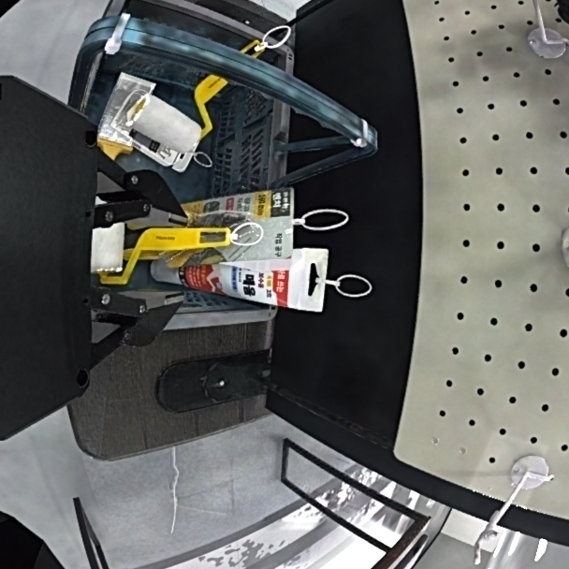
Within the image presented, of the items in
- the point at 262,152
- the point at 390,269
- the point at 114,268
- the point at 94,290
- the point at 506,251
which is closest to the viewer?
the point at 94,290

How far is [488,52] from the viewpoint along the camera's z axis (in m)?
0.158

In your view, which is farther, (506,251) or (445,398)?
(445,398)

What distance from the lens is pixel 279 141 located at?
270 mm

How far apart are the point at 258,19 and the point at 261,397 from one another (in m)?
0.665

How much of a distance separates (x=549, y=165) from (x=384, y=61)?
272 millimetres

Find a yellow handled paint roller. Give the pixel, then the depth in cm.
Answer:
[150, 111], 24.9 cm

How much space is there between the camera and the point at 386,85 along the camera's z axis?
30.8cm

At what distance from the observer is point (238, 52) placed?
0.109 meters

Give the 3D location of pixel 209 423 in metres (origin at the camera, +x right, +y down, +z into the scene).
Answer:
(-0.117, 0.213, 0.415)

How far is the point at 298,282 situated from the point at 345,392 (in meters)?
0.189

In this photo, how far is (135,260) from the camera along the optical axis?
0.868ft

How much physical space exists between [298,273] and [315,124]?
283 millimetres

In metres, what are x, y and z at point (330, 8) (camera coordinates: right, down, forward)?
(0.078, -0.483, 0.360)

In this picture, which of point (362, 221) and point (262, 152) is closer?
point (262, 152)

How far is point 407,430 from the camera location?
24.2 centimetres

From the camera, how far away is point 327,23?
371 mm

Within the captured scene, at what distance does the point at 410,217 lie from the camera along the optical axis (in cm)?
30.1
